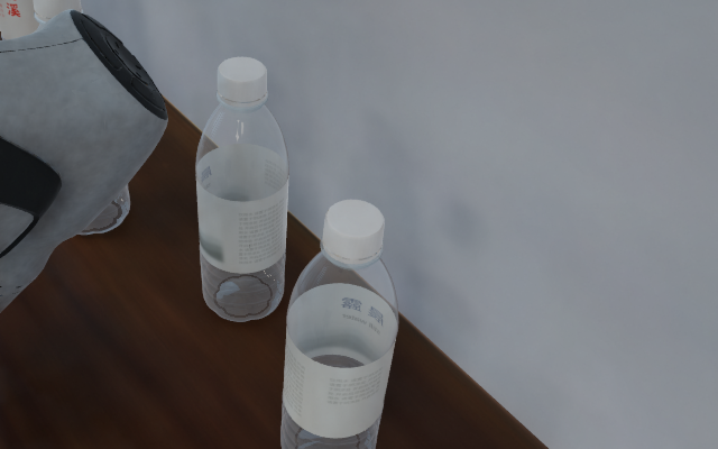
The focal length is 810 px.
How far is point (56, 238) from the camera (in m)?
0.419
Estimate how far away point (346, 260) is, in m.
0.411
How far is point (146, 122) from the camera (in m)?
0.394
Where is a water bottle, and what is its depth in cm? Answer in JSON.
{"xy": [353, 313], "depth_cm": 42.4}
